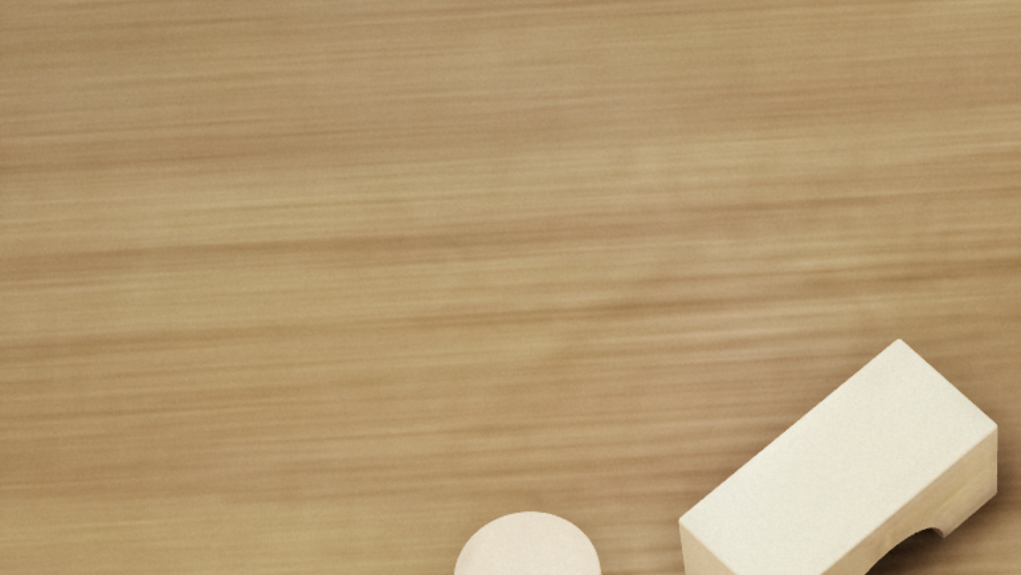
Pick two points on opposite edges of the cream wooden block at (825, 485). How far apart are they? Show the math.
Real span ≈ 3.2 cm
Edge pixels: (783, 433), (883, 555)
Apparent span = √((883 - 783)² + (555 - 433)²) = 158 px
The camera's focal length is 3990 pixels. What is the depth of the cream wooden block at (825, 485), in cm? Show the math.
Distance = focal length · real span / apparent span = 3990 · 3.2 / 158 = 80.8 cm
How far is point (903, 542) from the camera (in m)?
0.828
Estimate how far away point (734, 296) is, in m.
0.858
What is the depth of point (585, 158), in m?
0.876
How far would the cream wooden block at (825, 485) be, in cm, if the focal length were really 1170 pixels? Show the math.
Distance = focal length · real span / apparent span = 1170 · 3.2 / 158 = 23.7 cm
